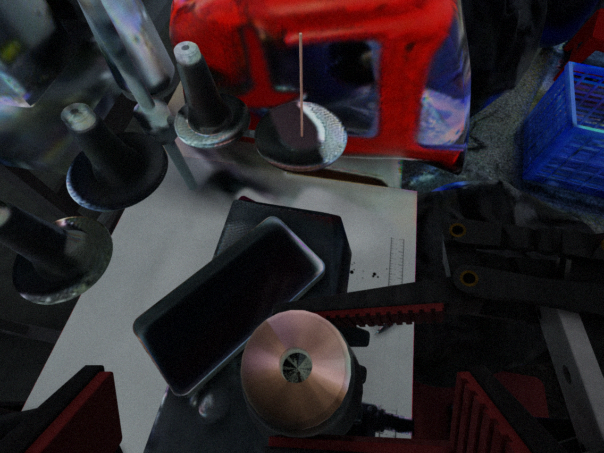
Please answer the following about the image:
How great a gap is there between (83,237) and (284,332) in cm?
41.2

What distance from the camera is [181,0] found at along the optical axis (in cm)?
48.0

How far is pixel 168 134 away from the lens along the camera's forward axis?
0.50 metres

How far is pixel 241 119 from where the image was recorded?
46.3 cm

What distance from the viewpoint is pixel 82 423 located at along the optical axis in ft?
0.23

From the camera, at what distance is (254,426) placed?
255 millimetres

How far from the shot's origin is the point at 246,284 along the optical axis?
0.29 metres

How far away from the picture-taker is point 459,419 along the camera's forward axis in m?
0.08

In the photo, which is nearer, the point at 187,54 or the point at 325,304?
the point at 325,304

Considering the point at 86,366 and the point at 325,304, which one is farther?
the point at 325,304

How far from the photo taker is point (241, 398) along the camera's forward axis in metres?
0.26

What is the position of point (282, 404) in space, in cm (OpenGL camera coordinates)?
(-0.5, -4.5, -8.2)

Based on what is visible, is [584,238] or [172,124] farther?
[172,124]

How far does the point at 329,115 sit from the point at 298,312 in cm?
41.8

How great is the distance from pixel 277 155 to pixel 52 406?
0.39 m

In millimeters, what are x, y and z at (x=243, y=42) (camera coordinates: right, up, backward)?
(-85, 268, -476)

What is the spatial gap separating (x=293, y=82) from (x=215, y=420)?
1.556 feet
